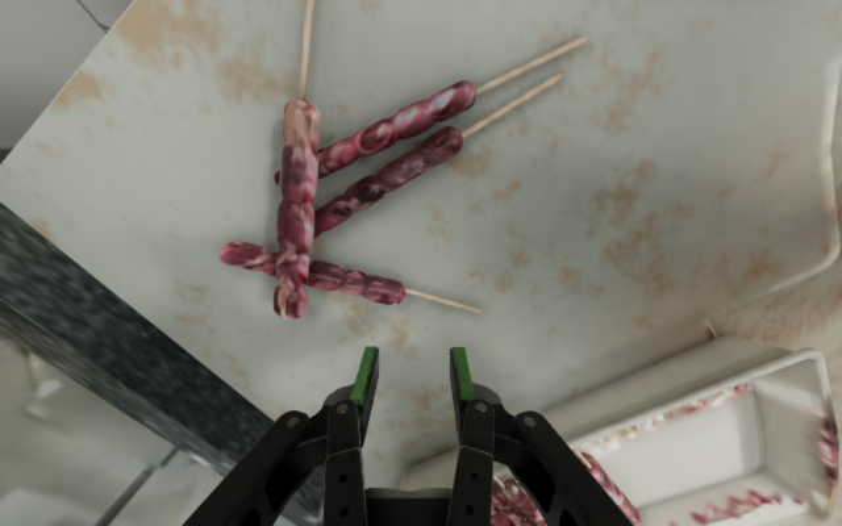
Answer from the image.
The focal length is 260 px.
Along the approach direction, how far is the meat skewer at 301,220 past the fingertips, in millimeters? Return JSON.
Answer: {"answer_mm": 39}
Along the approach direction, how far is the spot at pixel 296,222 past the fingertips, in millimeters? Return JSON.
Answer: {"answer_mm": 38}
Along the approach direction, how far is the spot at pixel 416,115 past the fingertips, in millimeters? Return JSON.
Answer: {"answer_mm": 54}
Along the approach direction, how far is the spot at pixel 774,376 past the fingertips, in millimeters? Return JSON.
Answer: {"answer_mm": 57}
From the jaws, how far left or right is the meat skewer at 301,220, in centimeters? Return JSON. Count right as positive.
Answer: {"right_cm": -7.4}
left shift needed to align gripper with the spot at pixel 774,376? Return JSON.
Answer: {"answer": false}
